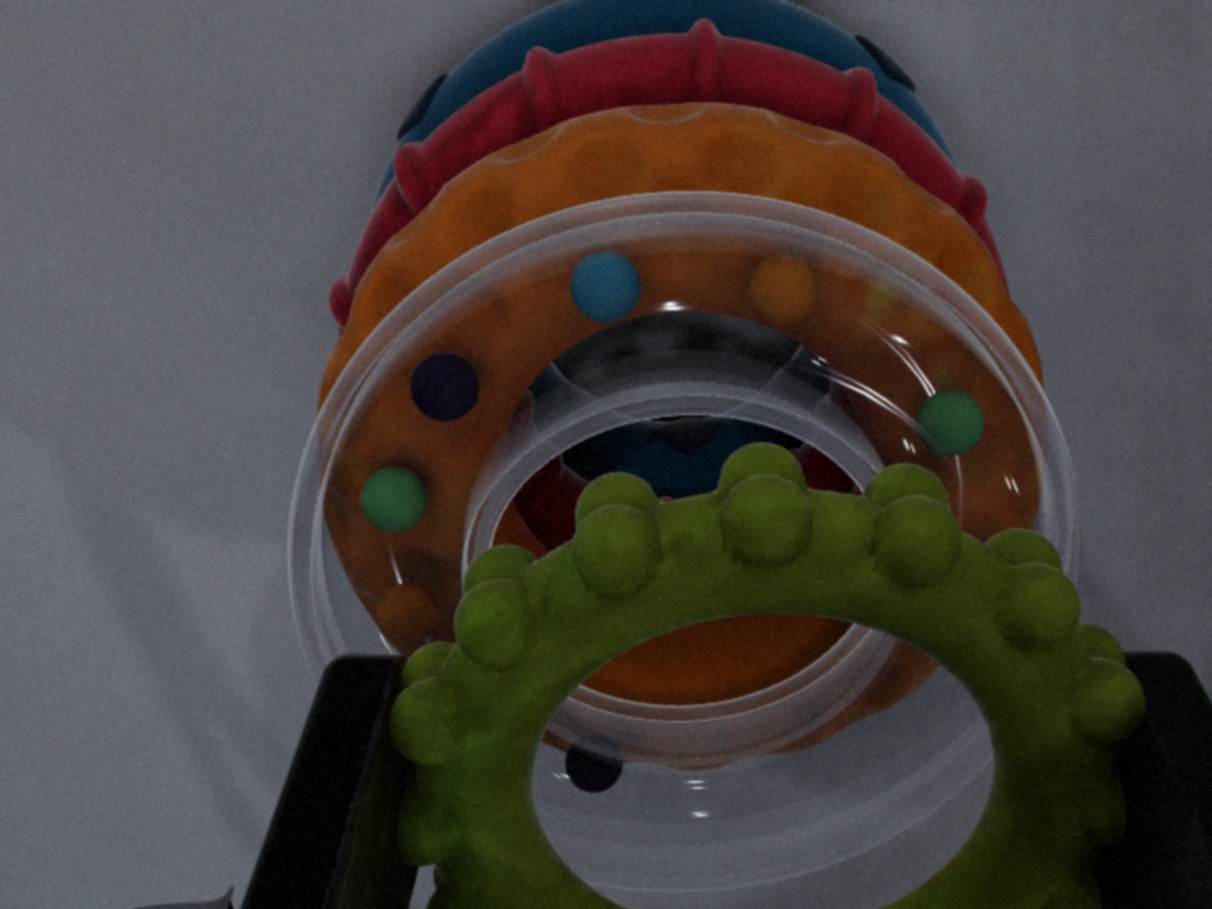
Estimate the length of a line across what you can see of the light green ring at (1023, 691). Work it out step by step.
Physical size ~ 6.2 cm
Opposite edges: (394, 702), (1145, 702)
Apparent size = 1145 - 394 = 751 px
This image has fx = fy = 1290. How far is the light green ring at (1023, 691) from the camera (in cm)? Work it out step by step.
Distance from the camera = focal length * physical size / apparent size = 1290 * 6.2 / 751 = 10.6 cm
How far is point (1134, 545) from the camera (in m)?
0.25
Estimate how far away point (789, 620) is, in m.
0.16
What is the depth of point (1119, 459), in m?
0.24
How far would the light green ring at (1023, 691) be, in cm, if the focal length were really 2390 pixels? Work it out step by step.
Distance from the camera = focal length * physical size / apparent size = 2390 * 6.2 / 751 = 19.7 cm
